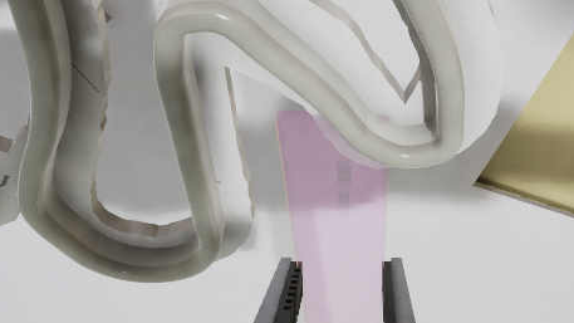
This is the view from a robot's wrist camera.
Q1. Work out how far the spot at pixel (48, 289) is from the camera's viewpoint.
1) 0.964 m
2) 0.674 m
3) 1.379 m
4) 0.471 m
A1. 4)

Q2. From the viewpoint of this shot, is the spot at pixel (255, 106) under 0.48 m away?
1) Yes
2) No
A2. 1)

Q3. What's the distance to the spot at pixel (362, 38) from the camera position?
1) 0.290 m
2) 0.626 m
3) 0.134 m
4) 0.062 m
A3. 3)

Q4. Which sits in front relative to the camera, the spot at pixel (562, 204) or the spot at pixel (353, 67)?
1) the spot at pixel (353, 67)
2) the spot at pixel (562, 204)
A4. 1)

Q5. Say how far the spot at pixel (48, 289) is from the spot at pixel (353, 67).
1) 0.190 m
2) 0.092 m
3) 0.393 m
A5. 3)

